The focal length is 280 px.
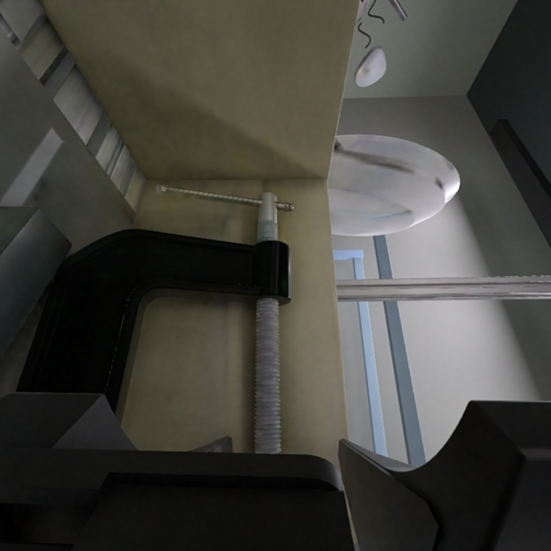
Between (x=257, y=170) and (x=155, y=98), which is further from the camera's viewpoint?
(x=257, y=170)

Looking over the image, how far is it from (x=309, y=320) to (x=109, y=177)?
180 millimetres

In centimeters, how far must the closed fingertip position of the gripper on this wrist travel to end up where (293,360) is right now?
5.0

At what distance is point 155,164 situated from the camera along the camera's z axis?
240 millimetres

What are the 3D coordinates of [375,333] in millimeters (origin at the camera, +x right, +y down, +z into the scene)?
(652, 376, 1798)

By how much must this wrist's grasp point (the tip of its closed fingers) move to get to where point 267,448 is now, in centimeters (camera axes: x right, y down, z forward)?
(-0.9, 0.4, 0.3)

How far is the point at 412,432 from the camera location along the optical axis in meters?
1.04

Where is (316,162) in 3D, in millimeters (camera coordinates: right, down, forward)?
(35, -95, 233)

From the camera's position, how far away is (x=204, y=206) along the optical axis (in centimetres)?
24.1

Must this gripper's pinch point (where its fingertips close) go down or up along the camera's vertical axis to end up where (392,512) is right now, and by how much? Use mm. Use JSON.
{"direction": "up", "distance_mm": 22}

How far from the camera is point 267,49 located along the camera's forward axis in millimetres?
162

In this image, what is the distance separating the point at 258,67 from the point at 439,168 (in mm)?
355

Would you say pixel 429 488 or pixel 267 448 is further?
pixel 267 448

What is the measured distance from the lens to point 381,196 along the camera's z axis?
1.432 feet

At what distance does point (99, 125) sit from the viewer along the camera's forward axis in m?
0.21

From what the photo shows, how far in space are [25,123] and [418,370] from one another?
1948mm

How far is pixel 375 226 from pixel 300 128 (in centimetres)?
39.1

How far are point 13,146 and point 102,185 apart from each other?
0.06 m

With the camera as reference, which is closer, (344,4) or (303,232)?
(344,4)

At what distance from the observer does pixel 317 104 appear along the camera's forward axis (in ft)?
0.62

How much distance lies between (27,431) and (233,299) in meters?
0.14

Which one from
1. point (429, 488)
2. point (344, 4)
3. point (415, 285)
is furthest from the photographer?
point (415, 285)

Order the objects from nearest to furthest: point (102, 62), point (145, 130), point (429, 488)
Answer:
point (429, 488), point (102, 62), point (145, 130)

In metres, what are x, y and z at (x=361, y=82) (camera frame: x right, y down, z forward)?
(0.155, -0.345, 0.495)

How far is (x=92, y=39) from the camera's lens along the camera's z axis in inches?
6.28

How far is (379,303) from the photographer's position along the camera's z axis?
1.90m

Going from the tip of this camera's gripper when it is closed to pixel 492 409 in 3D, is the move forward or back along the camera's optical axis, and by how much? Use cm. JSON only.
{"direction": "back", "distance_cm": 9.8}
